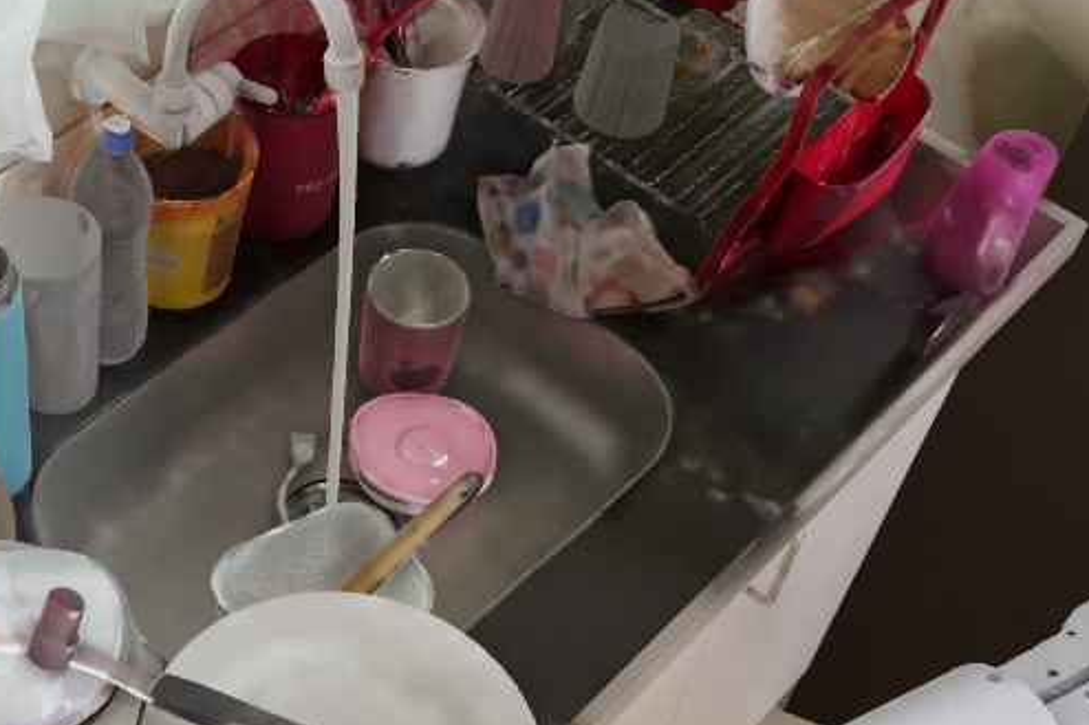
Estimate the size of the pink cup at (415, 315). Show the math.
Real size ≈ 11.3 cm
Opposite edges: (409, 392), (422, 249)
Size in the image = √((422 − 409)² + (392 − 249)²) = 144 px
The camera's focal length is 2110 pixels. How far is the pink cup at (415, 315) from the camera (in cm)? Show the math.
Distance = focal length × real size / size in the image = 2110 × 11.3 / 144 = 165.6 cm
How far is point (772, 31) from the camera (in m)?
1.527
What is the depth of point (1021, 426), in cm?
194.7
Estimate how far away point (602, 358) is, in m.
1.640
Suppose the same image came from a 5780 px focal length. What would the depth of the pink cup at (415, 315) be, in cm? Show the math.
Distance = focal length × real size / size in the image = 5780 × 11.3 / 144 = 453.6 cm
